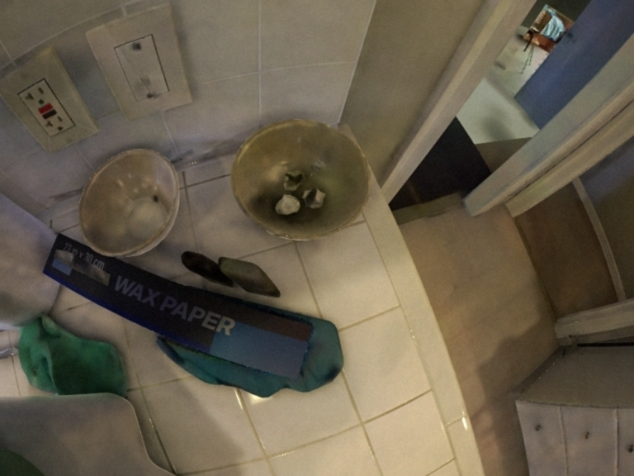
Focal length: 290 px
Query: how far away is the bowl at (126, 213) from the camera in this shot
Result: Looking through the camera, the bowl at (126, 213) is about 31.0 centimetres away.
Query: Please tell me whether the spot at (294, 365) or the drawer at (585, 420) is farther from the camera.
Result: Out of the spot at (294, 365) and the drawer at (585, 420), the one further from the camera is the drawer at (585, 420).
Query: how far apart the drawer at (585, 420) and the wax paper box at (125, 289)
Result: The distance separating the drawer at (585, 420) and the wax paper box at (125, 289) is roughly 148.5 centimetres.
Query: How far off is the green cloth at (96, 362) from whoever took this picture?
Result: The range from the camera to the green cloth at (96, 362) is 23.9 centimetres.
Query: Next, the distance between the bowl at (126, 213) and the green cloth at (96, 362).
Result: Straight-line distance, the bowl at (126, 213) to the green cloth at (96, 362): 18.4 centimetres.
